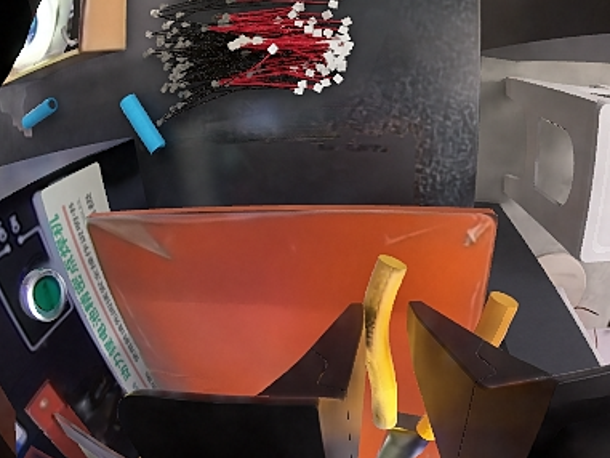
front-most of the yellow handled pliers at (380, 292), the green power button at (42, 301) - The yellow handled pliers
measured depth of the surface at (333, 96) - 228 mm
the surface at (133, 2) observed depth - 224 mm
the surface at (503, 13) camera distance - 449 mm
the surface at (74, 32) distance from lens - 225 mm
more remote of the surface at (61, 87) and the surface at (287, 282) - The surface at (61, 87)
